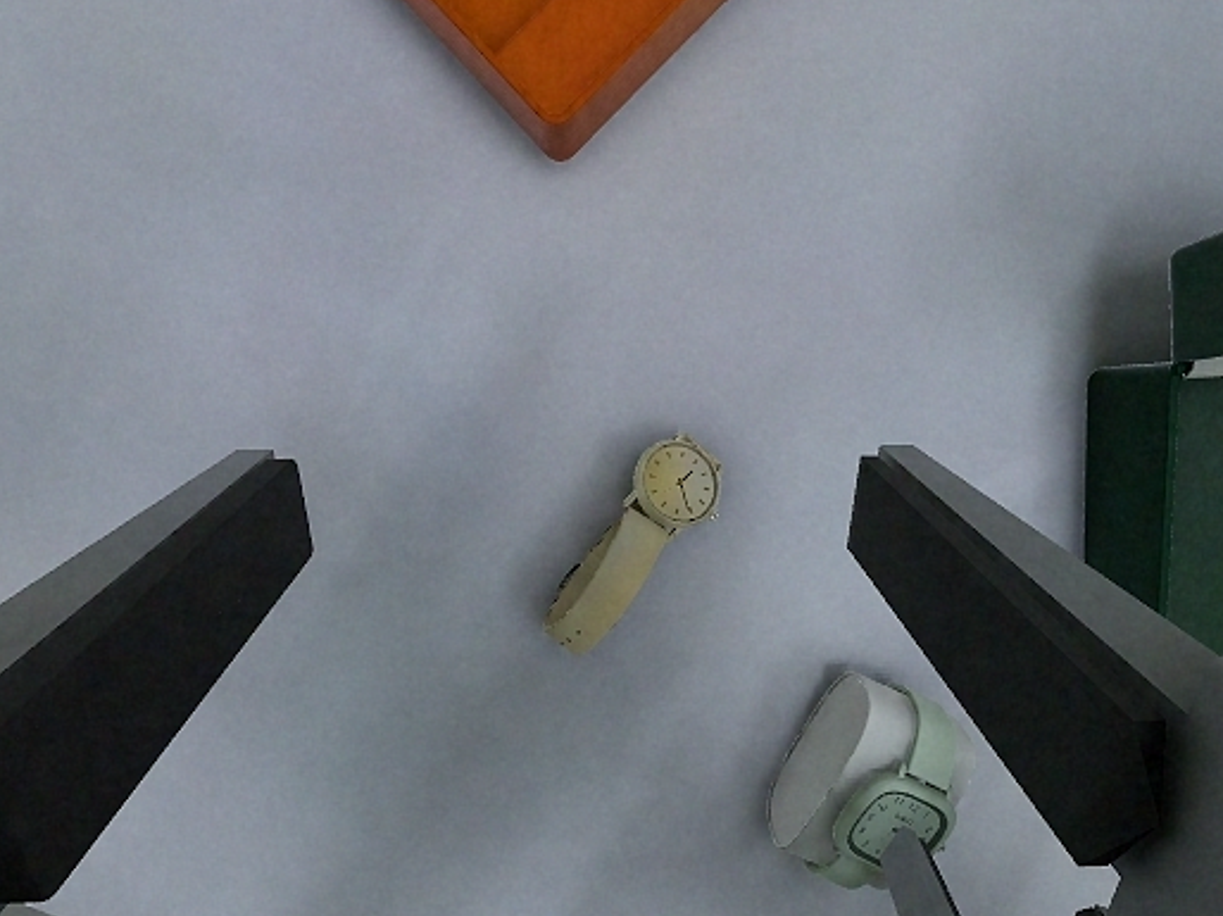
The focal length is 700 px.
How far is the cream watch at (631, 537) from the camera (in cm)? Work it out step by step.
Actual size ≈ 8.6 cm
Edge pixels: (542, 630), (711, 454)
Size in the image = √((711 − 542)² + (630 − 454)²) = 244 px
Distance = focal length × actual size / size in the image = 700 × 8.6 / 244 = 24.7 cm
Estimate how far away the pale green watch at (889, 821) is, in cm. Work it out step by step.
Actual size ≈ 7.1 cm
Edge pixels: (856, 889), (944, 711)
Size in the image = √((944 − 856)² + (889 − 711)²) = 199 px
Distance = focal length × actual size / size in the image = 700 × 7.1 / 199 = 25.0 cm
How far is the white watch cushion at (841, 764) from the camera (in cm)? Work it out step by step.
Actual size ≈ 6.9 cm
Edge pixels: (786, 851), (891, 688)
Size in the image = √((891 − 786)² + (851 − 688)²) = 194 px
Distance = focal length × actual size / size in the image = 700 × 6.9 / 194 = 24.9 cm
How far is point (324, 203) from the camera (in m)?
0.246
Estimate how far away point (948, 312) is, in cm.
26.2
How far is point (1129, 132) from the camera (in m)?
0.257
